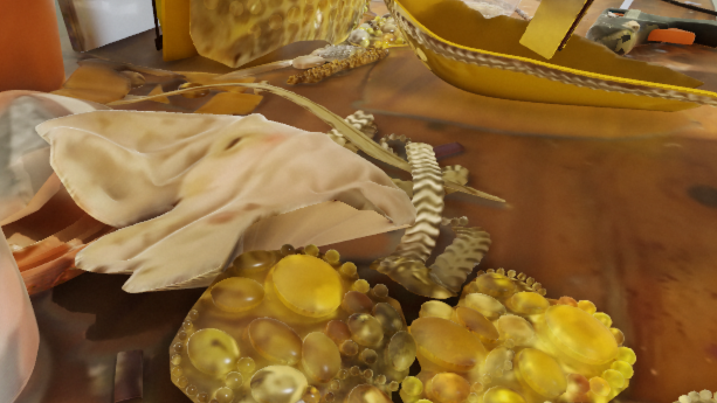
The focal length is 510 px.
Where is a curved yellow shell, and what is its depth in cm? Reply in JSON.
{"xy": [462, 60], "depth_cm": 30.6}
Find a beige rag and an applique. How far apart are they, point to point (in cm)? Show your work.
Beige rag: pixel (226, 178), depth ≈ 20.8 cm
Applique: pixel (271, 360), depth ≈ 15.7 cm
Offset across the image ≈ 6.9 cm
Depth offset = 20.8 − 15.7 = 5.1 cm
Straight-line distance = √(offset across the image² + depth offset²) = √(6.9² + 5.1²) = 8.6 cm
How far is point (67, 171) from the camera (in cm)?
20.2
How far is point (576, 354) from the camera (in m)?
0.164
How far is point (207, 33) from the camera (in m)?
0.365
